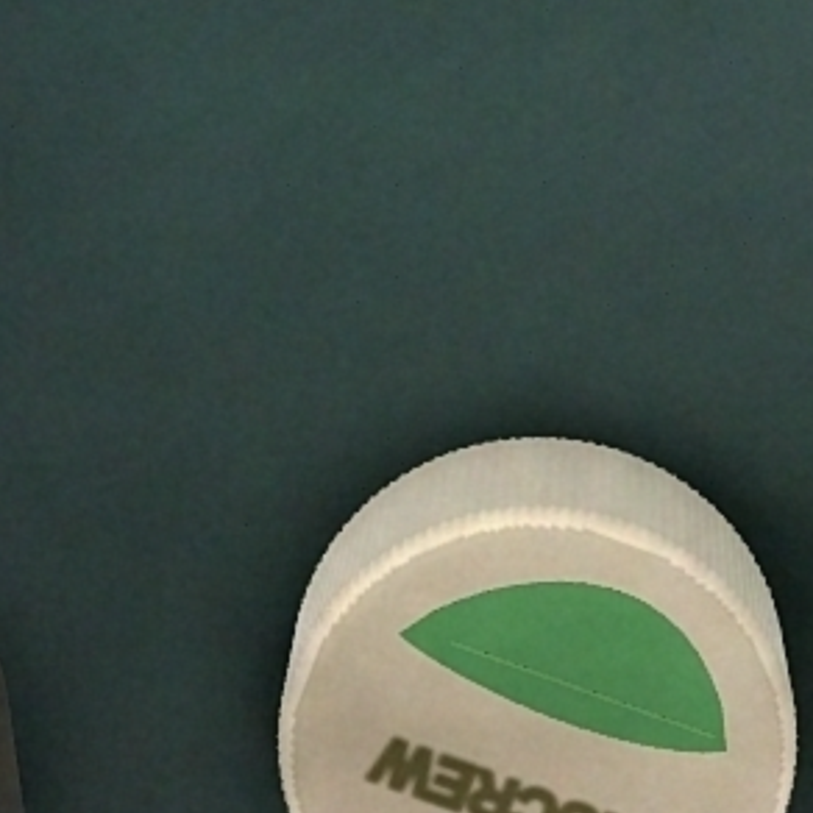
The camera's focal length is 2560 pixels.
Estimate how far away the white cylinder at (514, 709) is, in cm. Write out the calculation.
True size: about 3.0 cm
Endpoints: (281, 709), (792, 709)
Size in pixels = 792 - 281 = 511 px
Depth = focal length * true size / size in pixels = 2560 * 3.0 / 511 = 15.0 cm
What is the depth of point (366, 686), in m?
0.151
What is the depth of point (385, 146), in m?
0.156
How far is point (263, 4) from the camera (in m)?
0.154
